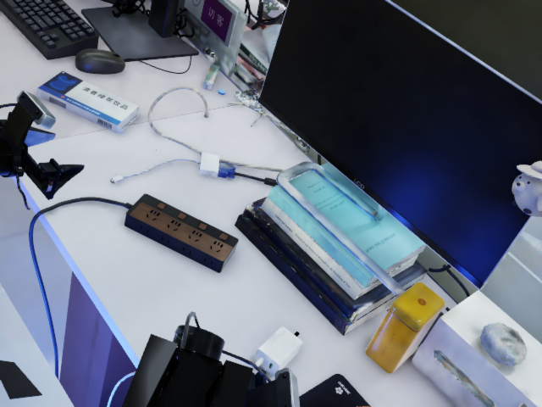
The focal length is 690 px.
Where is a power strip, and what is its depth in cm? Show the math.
Location: (179, 227)
Edge pixels: (125, 204), (231, 257)
Span in the image = √((231 - 125)² + (257 - 204)²) = 119 px
True span ≈ 21.3 cm
Distance from the camera = focal length × true span / span in the image = 690 × 21.3 / 119 = 123.5 cm
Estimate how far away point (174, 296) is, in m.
1.117
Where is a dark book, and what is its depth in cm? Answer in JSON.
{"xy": [268, 248], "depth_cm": 123.0}
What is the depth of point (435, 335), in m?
1.087
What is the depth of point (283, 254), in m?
1.218
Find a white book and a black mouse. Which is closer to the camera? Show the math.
White book: pixel (347, 285), depth ≈ 116.0 cm
Black mouse: pixel (104, 64), depth ≈ 151.5 cm
Compare the depths: 116.0 < 151.5
Closer: white book
